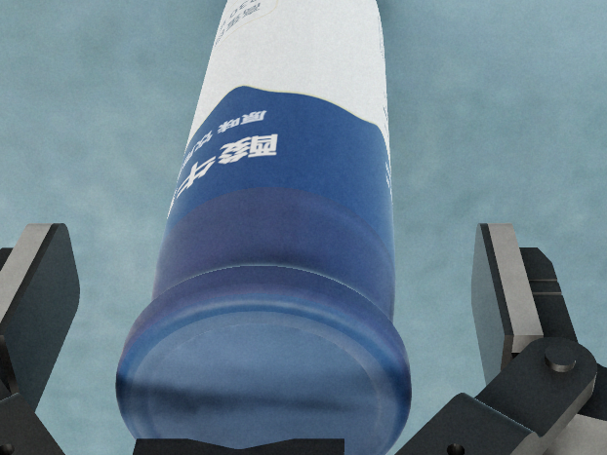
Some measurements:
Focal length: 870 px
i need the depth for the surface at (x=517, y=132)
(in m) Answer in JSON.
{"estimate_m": 0.308}

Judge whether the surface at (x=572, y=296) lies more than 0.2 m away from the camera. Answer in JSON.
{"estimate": true}

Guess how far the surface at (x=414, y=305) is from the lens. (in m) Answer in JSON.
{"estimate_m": 0.357}

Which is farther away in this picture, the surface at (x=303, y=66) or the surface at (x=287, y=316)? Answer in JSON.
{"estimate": "surface at (x=303, y=66)"}

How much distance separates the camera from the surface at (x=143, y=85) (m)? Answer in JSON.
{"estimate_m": 0.303}

